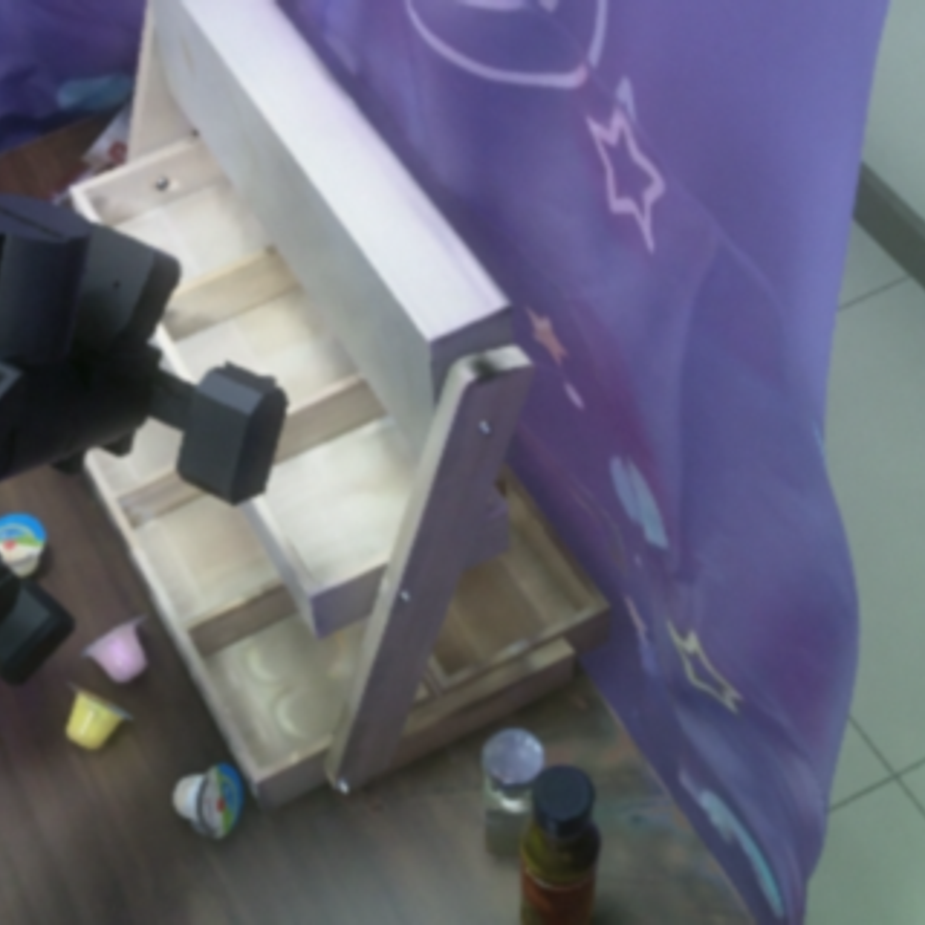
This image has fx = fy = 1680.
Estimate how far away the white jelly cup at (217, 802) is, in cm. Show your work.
Physical span ≈ 4.3 cm
Opposite edges: (192, 778), (235, 820)
Span in the image = √((235 − 192)² + (820 − 778)²) = 60 px
Depth = focal length × physical span / span in the image = 1680 × 4.3 / 60 = 120.4 cm
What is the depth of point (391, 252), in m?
0.897
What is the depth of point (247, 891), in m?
1.128
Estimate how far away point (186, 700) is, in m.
1.220
